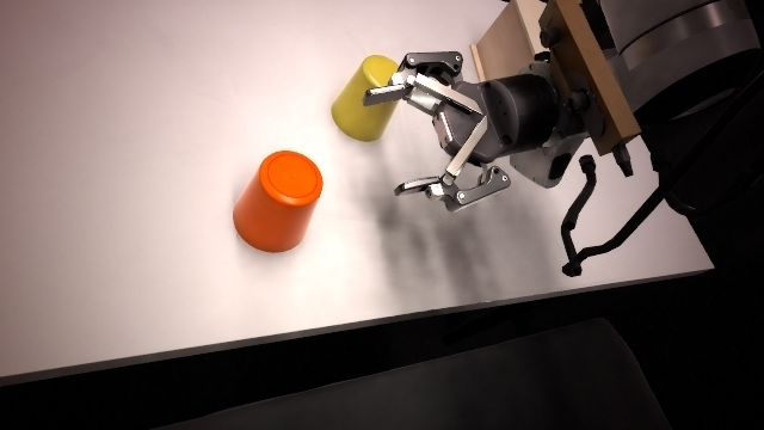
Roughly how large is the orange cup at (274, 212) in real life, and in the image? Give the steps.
Actual span ≈ 10.5 cm
Edge pixels: (252, 247), (309, 158)
Apparent span = sqrt((309 - 252)^2 + (247 - 158)^2) = 106 px
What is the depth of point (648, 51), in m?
0.38
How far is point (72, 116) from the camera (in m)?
0.42
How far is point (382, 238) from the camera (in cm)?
51.1
